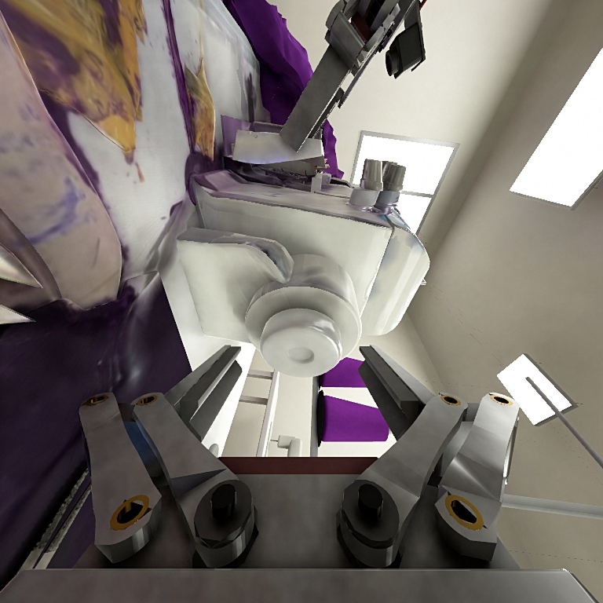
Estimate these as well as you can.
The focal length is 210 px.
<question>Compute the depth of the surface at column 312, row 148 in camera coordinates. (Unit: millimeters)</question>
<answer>197 mm</answer>
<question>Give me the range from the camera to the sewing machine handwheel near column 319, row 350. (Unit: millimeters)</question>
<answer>155 mm</answer>
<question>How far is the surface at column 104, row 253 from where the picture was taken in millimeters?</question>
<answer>98 mm</answer>
